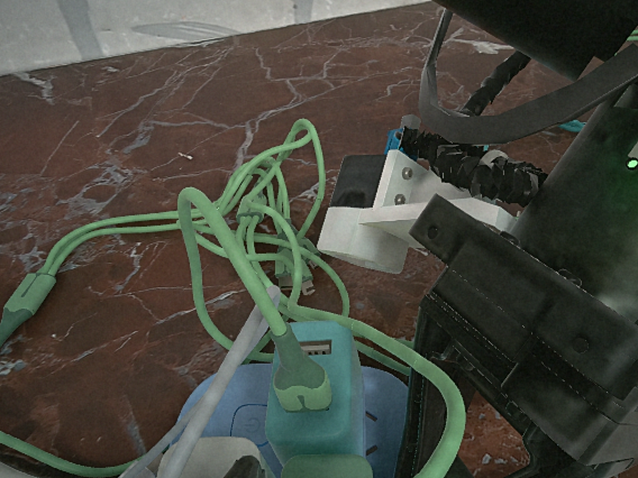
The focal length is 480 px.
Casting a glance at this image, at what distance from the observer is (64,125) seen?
1.229 feet

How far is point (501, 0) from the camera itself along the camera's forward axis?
12.7 centimetres

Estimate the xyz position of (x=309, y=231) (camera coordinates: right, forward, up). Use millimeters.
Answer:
(-5, 294, 5)

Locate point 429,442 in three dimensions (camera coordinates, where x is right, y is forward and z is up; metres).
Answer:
(0.036, 0.157, -0.066)

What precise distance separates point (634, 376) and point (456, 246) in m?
0.046

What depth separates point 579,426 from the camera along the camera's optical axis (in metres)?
0.091

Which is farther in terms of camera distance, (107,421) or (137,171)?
(137,171)

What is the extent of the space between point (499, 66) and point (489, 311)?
182 mm

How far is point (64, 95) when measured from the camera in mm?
399

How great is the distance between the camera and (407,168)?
189 millimetres

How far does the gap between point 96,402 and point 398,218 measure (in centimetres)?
16.7

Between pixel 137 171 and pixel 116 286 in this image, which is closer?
pixel 116 286

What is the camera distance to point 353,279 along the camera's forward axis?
0.883 feet

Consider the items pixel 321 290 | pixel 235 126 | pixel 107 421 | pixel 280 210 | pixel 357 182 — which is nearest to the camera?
pixel 357 182

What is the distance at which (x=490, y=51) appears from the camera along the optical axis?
0.414m

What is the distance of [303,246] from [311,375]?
152 millimetres

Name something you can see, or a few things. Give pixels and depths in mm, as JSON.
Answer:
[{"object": "green charging cable", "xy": [290, 358], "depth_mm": 122}]

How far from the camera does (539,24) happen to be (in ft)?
0.410
